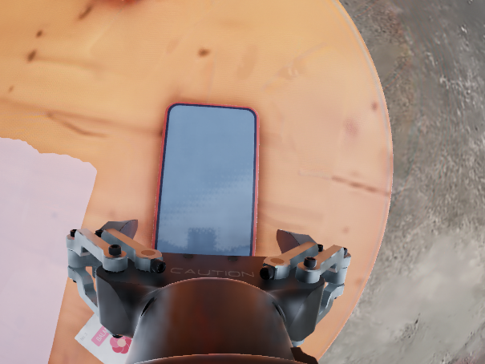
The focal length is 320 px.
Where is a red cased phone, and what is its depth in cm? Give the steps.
Pixel: (188, 219)
Endpoints: (158, 176), (257, 181)
Apparent size = √((257 − 158)² + (181 − 176)²) = 99 px
Real size ≈ 7.7 cm
Distance = focal length × real size ÷ apparent size = 320 × 7.7 ÷ 99 = 24.9 cm
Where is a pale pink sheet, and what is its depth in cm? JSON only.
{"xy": [15, 281], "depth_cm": 23.0}
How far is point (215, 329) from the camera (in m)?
0.06
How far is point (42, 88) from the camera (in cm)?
27.1
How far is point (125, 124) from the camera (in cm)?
26.2
